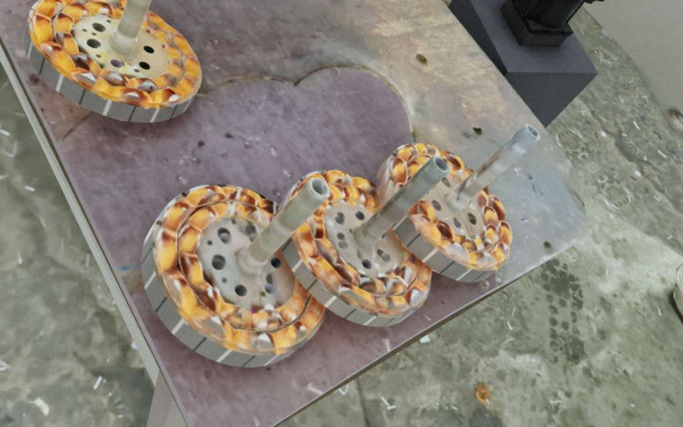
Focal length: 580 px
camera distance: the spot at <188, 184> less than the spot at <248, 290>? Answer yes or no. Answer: no
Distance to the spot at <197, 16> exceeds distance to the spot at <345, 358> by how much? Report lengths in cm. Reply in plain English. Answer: Around 12.1 cm deeper.
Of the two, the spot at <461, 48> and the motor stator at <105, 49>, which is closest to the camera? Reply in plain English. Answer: The motor stator at <105, 49> is closest.
